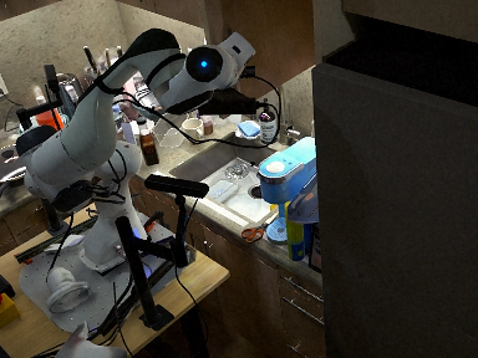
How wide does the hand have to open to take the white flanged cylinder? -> 0.12 metres, roughly.
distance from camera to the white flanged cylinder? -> 1.57 metres, roughly.
